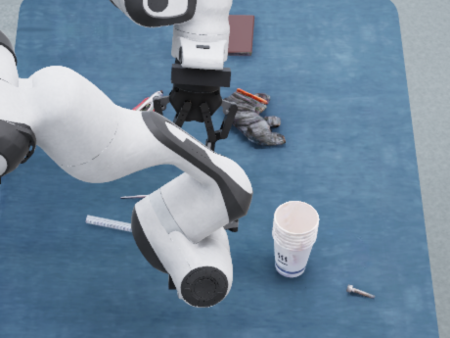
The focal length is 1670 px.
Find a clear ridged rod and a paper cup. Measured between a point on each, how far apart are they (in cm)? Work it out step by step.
Clear ridged rod: at (108, 222), depth ≈ 286.4 cm
Paper cup: at (299, 223), depth ≈ 281.7 cm
Offset in the image plane ≈ 32.9 cm
Depth offset = 286.4 - 281.7 = 4.7 cm
Straight-line distance = √(offset in the image plane² + depth offset²) = √(32.9² + 4.7²) = 33.2 cm
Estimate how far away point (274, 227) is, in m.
2.766
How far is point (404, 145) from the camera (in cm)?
308.1
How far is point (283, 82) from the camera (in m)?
3.166
